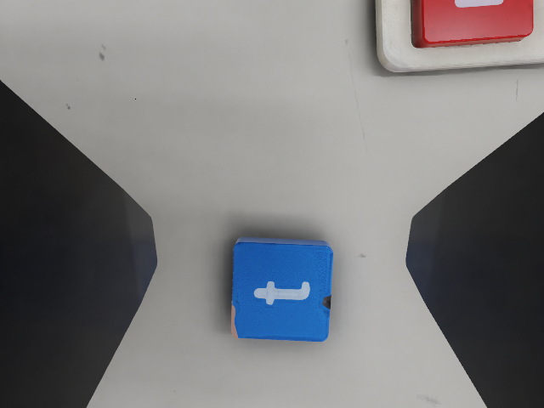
Question: How far must I translate sideways so my jaws align with pixel (x=408, y=137)? [mm]
Answer: 43 right

Question: How far must I translate sideways so my jaws align with pixel (x=171, y=57)? [mm]
Answer: 35 left

Question: How far must I translate sideways so my jaws align with pixel (x=64, y=77)? [mm]
Answer: 70 left

Question: In the direction the gripper is pointing, how far off is pixel (x=64, y=77)? [mm] Leave out the unit.
Answer: 67

Question: What's the approach-axis offset to pixel (x=408, y=137) from the fingertips? [mm] Leave out the unit.
Answer: 58

